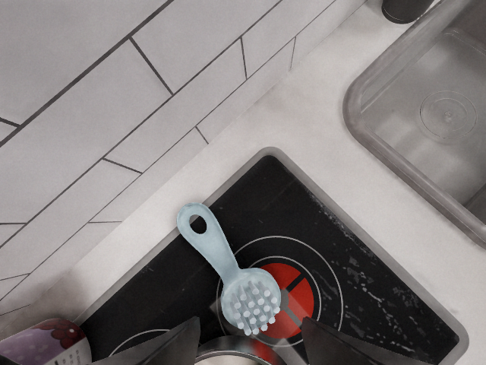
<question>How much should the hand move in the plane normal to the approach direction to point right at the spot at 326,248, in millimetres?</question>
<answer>58 mm to the right, then 11 mm up.</answer>
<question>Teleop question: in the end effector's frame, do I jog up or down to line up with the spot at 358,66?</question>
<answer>Up.</answer>
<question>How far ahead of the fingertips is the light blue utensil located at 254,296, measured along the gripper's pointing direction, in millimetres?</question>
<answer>Approx. 25 mm.</answer>
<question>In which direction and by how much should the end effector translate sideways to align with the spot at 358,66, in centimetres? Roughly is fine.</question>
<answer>10 cm to the right.</answer>
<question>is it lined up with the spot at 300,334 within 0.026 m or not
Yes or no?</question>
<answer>No.</answer>
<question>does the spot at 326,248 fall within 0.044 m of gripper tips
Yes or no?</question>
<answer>No.</answer>
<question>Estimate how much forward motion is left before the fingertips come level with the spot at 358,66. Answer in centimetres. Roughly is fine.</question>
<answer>Approx. 12 cm.</answer>
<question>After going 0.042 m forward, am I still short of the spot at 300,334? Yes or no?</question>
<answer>No.</answer>
